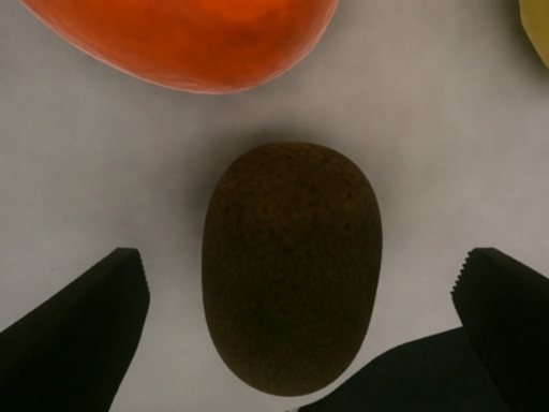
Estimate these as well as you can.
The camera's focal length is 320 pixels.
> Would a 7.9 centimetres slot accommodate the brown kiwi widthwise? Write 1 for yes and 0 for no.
1
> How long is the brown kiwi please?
6.8 centimetres
